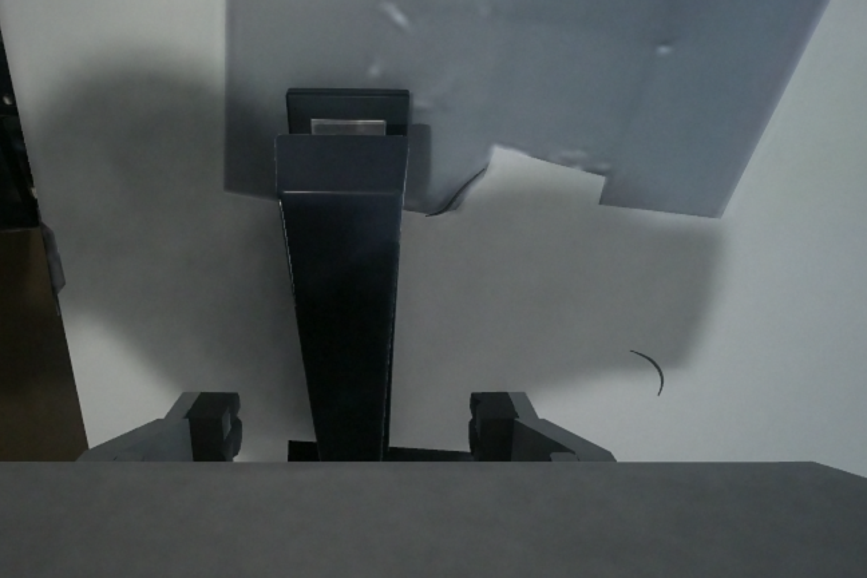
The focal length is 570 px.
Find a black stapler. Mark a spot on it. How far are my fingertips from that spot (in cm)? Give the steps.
Where the fingertips would meet: at (355, 412), depth ≈ 16.2 cm
Black stapler: at (333, 289), depth ≈ 16.6 cm
Forward = object depth - fingertip depth = 16.6 - 16.2 = 0.4 cm
Right of the fingertips ≈ -0.6 cm
Down from the fingertips ≈ -3.5 cm
Distance = √(forward² + right² + down²) = √(0.4² + (-0.6)² + (-3.5)²) = 3.6 cm
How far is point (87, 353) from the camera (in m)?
0.252
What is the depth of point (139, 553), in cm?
8.5
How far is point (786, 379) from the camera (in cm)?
26.0
